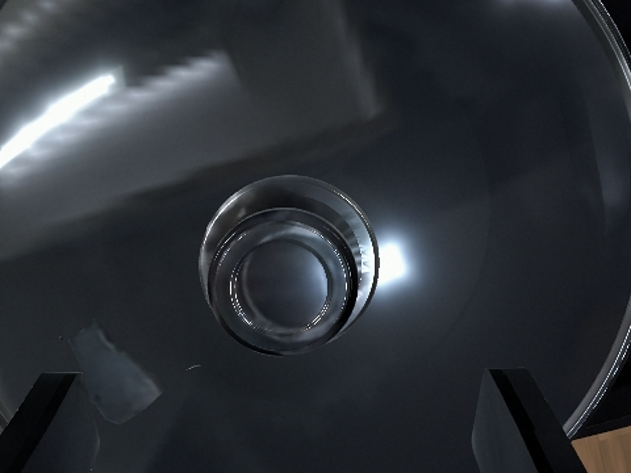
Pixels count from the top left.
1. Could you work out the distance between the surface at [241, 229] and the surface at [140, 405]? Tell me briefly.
Looks like 8.6 cm.
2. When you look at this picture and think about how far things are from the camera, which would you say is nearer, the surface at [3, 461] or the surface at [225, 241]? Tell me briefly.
It's the surface at [3, 461].
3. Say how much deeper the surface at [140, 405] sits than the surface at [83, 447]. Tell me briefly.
Around 8.4 cm, I think.
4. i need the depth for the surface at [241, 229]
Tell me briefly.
Roughly 13.7 cm from the viewpoint.
